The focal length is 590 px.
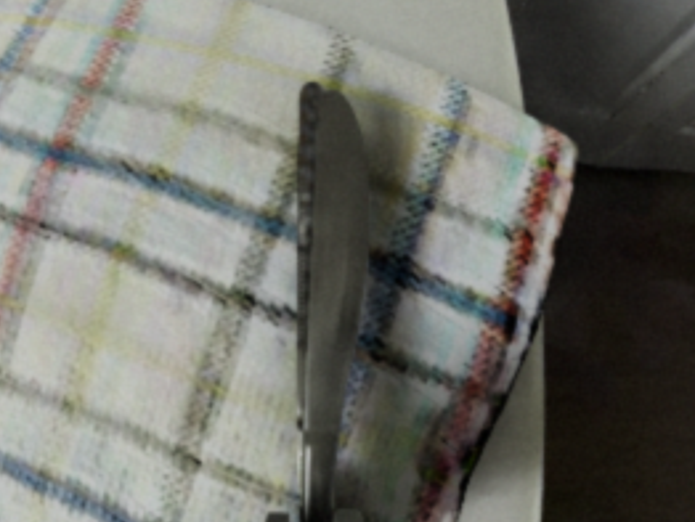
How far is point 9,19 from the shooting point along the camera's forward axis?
0.213 meters

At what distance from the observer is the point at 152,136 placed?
206 millimetres

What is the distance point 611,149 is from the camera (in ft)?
3.672

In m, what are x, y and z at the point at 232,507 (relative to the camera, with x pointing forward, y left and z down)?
(0.179, 0.038, 0.081)

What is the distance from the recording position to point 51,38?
0.212 metres

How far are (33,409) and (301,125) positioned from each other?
13.3cm

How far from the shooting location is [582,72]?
871mm

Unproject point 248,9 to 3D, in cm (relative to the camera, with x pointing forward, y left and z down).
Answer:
(22.1, 3.7, -10.3)

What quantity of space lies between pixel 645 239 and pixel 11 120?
1.294 meters

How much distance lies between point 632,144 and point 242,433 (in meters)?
1.120

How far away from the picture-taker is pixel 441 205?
0.208 m

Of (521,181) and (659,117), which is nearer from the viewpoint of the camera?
(521,181)

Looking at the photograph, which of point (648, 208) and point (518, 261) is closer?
point (518, 261)

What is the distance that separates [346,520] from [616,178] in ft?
4.200

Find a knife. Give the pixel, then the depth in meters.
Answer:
(309,147), 0.184 meters

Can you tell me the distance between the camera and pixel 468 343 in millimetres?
198

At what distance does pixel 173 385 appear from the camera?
0.187 m

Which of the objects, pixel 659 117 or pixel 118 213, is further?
pixel 659 117
